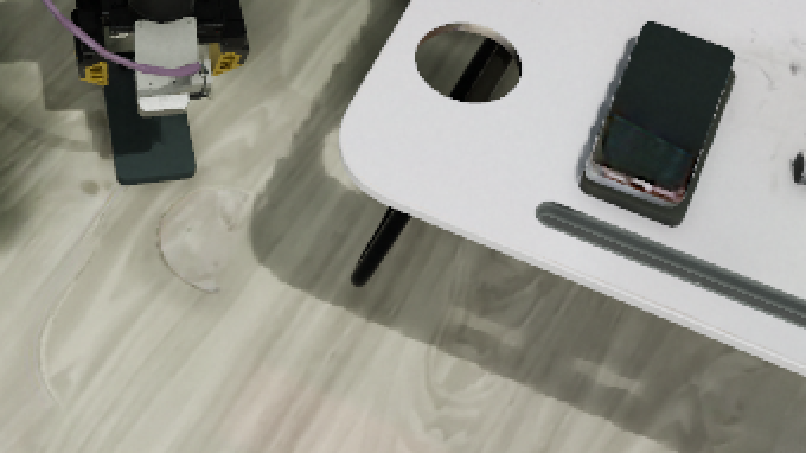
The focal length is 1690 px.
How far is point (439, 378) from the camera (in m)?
1.435
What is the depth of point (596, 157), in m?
1.218
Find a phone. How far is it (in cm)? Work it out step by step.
Pixel: (679, 96)
Edge pixels: (614, 93), (708, 128)
Size in pixels = √((708 - 614)² + (128 - 93)²) = 100 px
Actual size ≈ 7.2 cm
Depth = focal length × actual size / size in pixels = 1690 × 7.2 / 100 = 121.7 cm
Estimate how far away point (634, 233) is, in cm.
122.0
